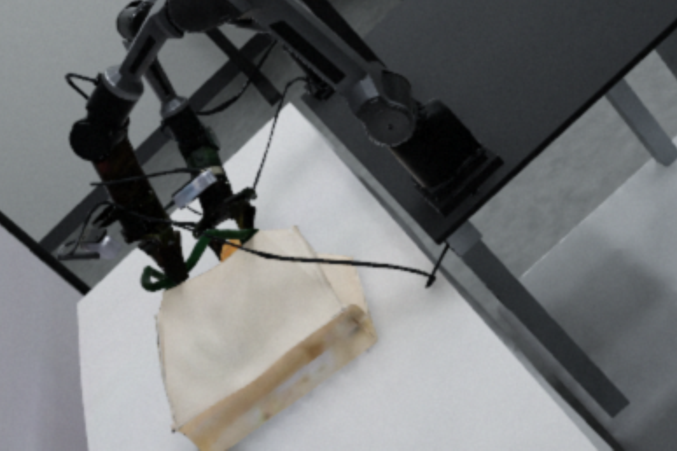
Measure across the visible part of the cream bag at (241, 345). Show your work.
Actual span ≈ 32.2 cm
Endpoints: (159, 363), (372, 319)
Span in the image = √((372 - 159)² + (363 - 319)²) = 217 px
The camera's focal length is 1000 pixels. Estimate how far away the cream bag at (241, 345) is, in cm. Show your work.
Distance from the camera = focal length · actual span / span in the image = 1000 · 32.2 / 217 = 148.4 cm
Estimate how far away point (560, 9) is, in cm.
149.3
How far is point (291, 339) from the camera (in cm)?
138.0
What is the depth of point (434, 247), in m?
2.84
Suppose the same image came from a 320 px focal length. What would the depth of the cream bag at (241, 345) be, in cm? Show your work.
Distance from the camera = focal length · actual span / span in the image = 320 · 32.2 / 217 = 47.5 cm
